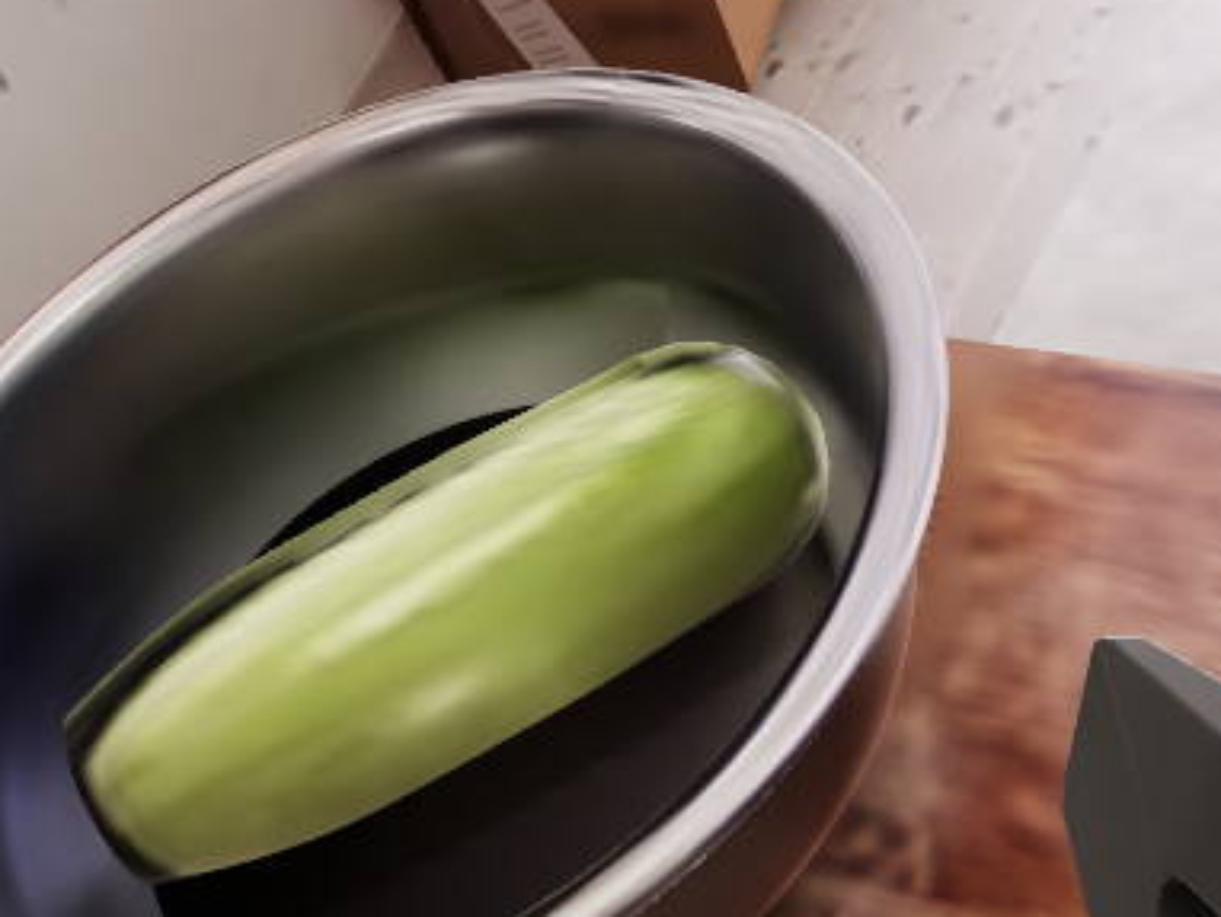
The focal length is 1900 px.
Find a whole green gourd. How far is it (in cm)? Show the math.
Location: (391, 627)
Edges: (88, 811), (812, 409)
Size in pixels = √((812 − 88)² + (811 − 409)²) = 828 px
Physical size ≈ 18.3 cm
Depth = focal length × physical size ÷ size in pixels = 1900 × 18.3 ÷ 828 = 42.0 cm
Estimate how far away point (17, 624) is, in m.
0.493
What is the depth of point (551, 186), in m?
0.501
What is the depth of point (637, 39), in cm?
180.4
